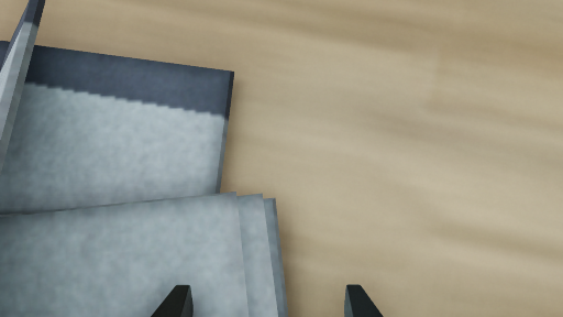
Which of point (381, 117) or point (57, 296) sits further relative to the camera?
point (381, 117)

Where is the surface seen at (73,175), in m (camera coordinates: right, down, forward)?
(-0.066, 0.005, 0.158)

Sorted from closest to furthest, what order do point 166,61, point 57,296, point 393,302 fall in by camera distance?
point 57,296, point 393,302, point 166,61

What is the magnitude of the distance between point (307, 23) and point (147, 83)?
2.41 inches

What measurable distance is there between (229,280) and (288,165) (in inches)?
1.80

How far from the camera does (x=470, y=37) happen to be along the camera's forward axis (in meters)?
0.182

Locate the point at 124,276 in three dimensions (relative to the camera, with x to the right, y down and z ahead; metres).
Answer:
(-0.042, 0.032, 0.134)

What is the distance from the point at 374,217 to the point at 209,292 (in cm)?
5.8

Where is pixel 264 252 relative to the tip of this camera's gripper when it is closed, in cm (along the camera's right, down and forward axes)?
(-0.2, -1.0, 1.1)

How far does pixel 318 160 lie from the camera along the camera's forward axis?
166mm

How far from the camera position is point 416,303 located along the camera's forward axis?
15.2 centimetres

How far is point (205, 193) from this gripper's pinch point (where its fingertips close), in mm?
42

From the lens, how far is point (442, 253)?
0.157m

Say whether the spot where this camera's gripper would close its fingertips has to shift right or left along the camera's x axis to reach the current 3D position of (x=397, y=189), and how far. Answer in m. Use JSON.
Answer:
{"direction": "right", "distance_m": 0.041}

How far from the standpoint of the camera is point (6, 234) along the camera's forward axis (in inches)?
5.30

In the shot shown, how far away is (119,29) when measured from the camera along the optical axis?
0.181 m

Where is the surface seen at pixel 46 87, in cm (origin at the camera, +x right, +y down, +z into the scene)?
(-7.9, -2.4, 16.7)

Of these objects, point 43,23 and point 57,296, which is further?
point 43,23

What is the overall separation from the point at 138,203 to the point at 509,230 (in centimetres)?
11.5

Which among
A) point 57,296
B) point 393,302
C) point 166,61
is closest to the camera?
point 57,296

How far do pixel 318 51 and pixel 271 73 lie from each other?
19 mm

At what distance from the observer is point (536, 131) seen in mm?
171

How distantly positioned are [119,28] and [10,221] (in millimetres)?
80

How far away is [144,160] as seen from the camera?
0.160 meters

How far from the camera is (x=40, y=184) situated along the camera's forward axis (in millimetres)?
157

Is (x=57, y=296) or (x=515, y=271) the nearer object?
(x=57, y=296)
